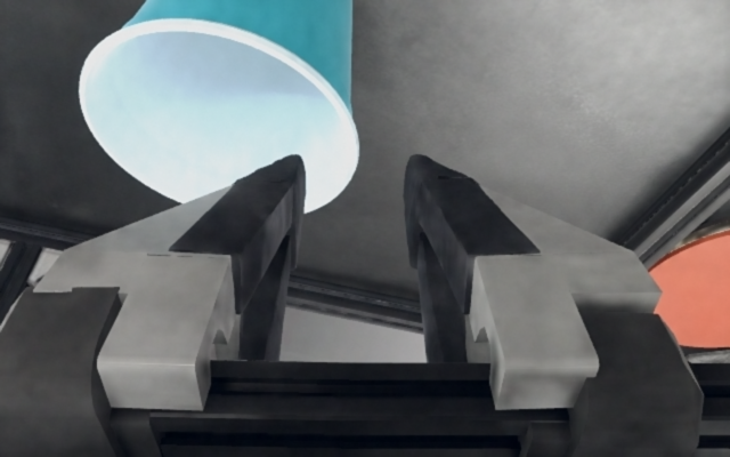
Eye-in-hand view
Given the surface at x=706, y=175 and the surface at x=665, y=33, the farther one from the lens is the surface at x=706, y=175.
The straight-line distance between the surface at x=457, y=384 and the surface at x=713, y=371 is 3.6 centimeters.
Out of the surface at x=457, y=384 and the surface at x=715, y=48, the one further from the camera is the surface at x=715, y=48.
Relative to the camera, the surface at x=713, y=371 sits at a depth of 9.1 centimeters.
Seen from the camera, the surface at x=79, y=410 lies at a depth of 7.9 centimeters.
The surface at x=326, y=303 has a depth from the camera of 52.0 centimeters.
